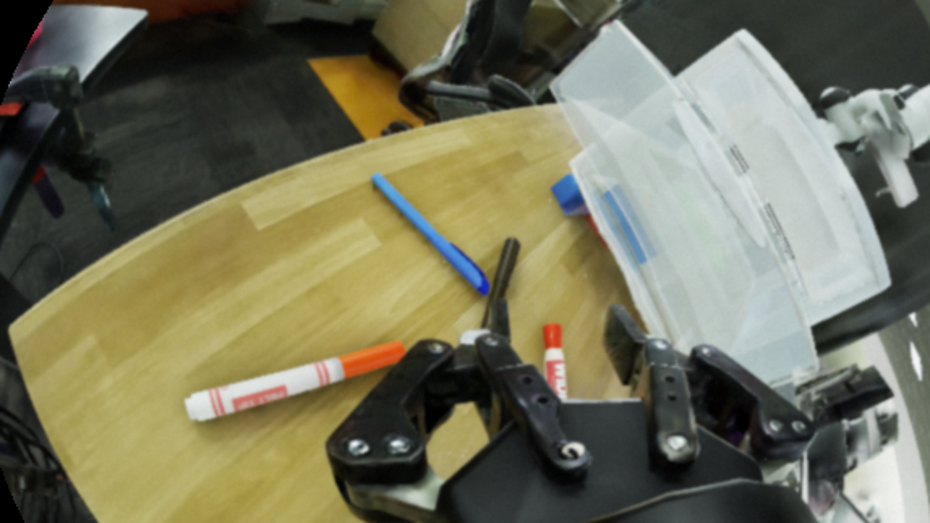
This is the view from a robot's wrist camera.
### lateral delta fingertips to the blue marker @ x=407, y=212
Left: 0.098 m.

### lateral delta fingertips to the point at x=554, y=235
Right: 0.042 m.

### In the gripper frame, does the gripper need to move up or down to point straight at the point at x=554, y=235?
Down.

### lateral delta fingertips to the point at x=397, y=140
Left: 0.121 m.

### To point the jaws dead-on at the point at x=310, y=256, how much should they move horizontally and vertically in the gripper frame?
Left: 0.153 m and up: 0.013 m.

